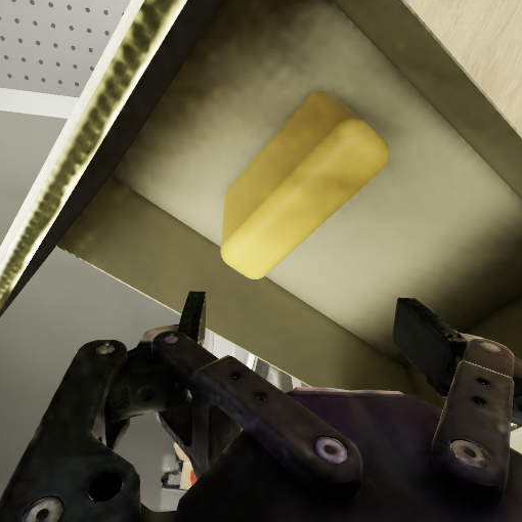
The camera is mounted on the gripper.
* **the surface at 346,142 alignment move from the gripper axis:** 6.6 centimeters to the right; 7.6 centimeters up
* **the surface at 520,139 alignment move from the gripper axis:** 20.1 centimeters to the right; 7.9 centimeters up
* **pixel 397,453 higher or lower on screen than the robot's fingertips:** lower
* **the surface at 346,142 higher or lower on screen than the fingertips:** higher
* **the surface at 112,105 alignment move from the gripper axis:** 8.3 centimeters to the left; 9.0 centimeters up
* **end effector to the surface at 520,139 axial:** 13.3 centimeters
